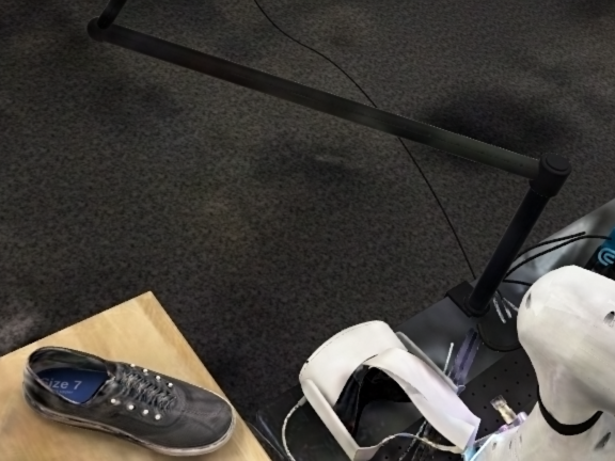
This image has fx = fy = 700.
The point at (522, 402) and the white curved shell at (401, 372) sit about 25 cm from each other.
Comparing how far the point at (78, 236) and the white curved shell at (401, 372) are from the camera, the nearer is the white curved shell at (401, 372).
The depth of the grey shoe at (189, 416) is 77 cm.
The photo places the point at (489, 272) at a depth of 107 cm.
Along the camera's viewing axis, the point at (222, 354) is 187 cm out.
